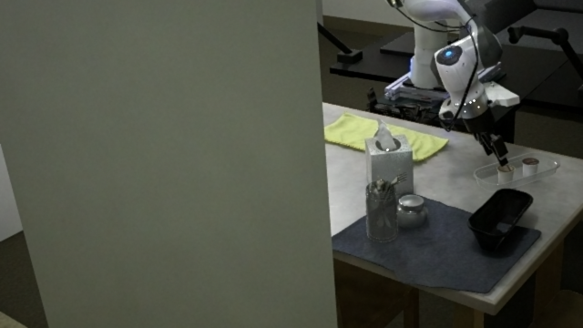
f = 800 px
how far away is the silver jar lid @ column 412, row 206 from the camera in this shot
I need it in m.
1.97 meters

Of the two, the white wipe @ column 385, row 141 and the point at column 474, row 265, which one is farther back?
the white wipe @ column 385, row 141

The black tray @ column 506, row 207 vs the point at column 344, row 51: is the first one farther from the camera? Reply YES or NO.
NO

